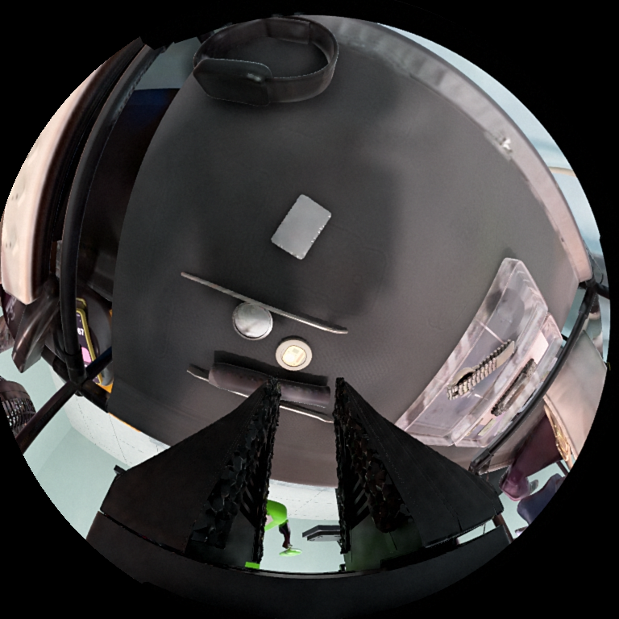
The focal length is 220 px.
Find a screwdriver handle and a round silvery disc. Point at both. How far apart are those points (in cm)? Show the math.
Screwdriver handle: at (246, 376), depth ≈ 12.6 cm
Round silvery disc: at (248, 320), depth ≈ 12.6 cm
Gap across the image ≈ 3.4 cm
Depth gap = 12.6 - 12.6 = 0.0 cm
Total distance = √(gap across the image² + depth gap²) = √(3.4² + 0.0²) = 3.4 cm
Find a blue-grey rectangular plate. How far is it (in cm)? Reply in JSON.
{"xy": [297, 226], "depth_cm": 10.8}
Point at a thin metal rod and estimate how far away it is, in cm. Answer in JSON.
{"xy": [227, 292], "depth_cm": 11.7}
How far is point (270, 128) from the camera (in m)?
0.091
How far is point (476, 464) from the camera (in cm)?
21.8
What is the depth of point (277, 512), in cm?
67.2
